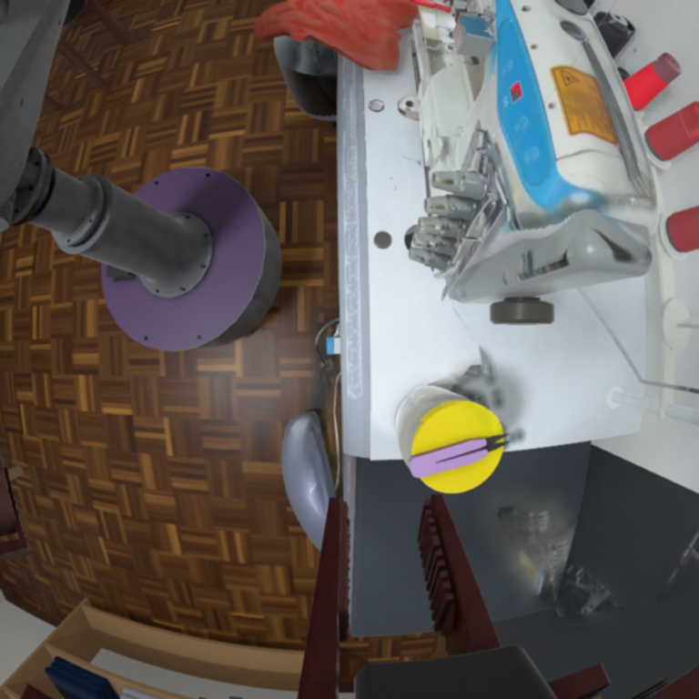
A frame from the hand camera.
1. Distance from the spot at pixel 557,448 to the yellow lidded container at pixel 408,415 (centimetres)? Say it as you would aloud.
forty-one centimetres
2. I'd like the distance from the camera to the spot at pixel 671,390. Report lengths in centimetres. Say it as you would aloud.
thirty-six centimetres
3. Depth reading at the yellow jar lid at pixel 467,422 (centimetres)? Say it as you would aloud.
thirty-seven centimetres
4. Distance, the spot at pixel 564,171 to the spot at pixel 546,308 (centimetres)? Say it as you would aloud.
eighteen centimetres
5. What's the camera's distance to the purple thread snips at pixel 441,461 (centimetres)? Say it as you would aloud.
thirty-six centimetres
